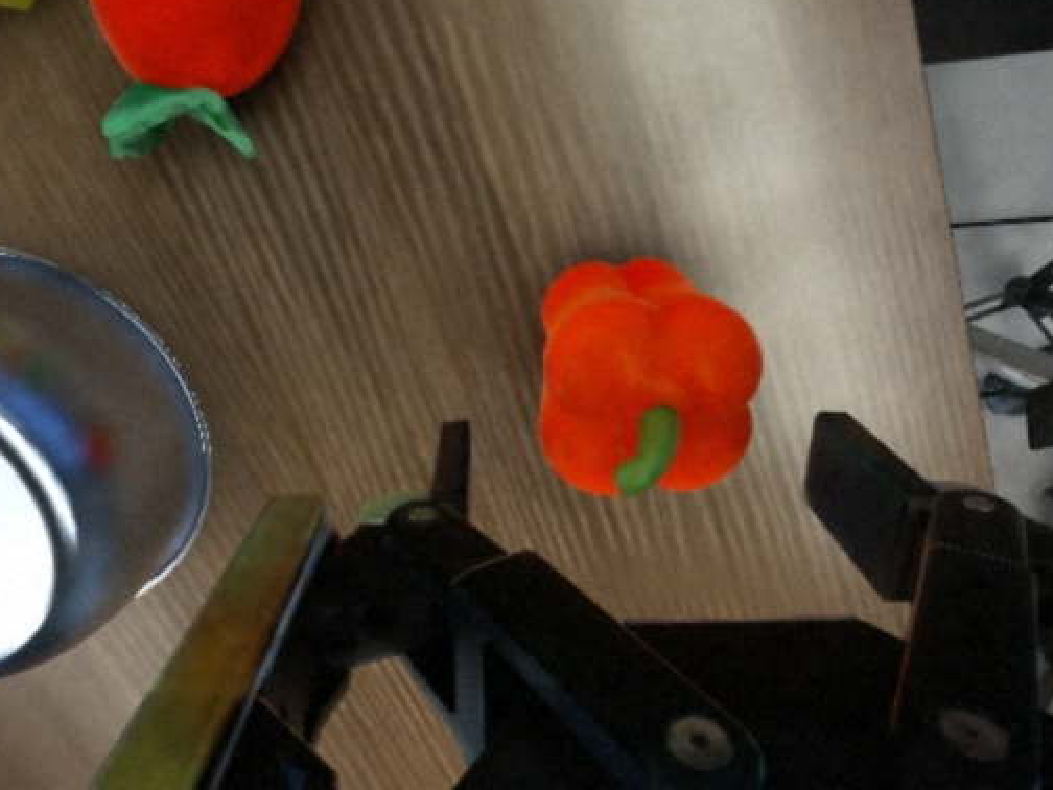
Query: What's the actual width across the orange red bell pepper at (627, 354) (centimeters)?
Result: I'd put it at 4.3 cm.
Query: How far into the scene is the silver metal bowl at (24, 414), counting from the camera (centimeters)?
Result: Somewhere near 16.3 cm.
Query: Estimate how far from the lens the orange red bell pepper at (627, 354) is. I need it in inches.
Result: Around 5.6 in.
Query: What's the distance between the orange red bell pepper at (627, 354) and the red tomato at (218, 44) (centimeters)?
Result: My estimate is 9.9 cm.
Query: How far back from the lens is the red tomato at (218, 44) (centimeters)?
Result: That's 14.3 cm.
